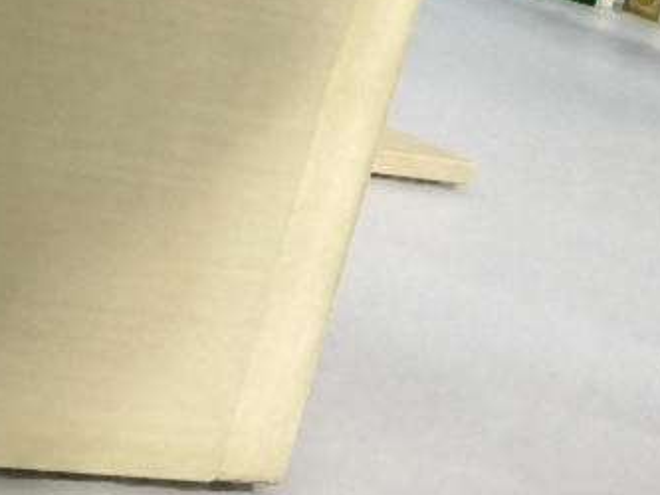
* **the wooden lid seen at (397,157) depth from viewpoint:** 50.6 centimetres
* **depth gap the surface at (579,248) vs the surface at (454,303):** 8.9 centimetres
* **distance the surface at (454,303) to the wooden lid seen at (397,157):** 10.4 centimetres
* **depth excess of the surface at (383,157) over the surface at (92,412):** 24.8 centimetres
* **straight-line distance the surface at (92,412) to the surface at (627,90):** 59.8 centimetres
